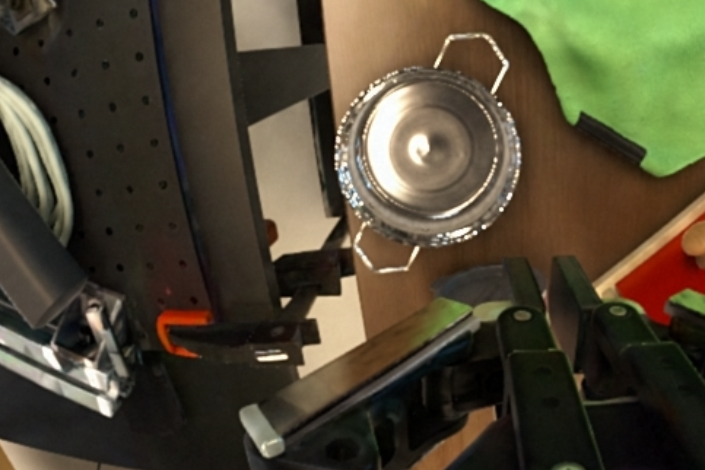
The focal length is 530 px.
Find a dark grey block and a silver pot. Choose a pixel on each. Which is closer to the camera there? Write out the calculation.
Dark grey block: pixel (34, 280), depth ≈ 24.1 cm
Silver pot: pixel (390, 151), depth ≈ 31.2 cm
Comparison: 24.1 < 31.2
Closer to the camera: dark grey block
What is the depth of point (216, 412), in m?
0.345
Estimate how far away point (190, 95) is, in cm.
28.0
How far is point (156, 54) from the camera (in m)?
0.264
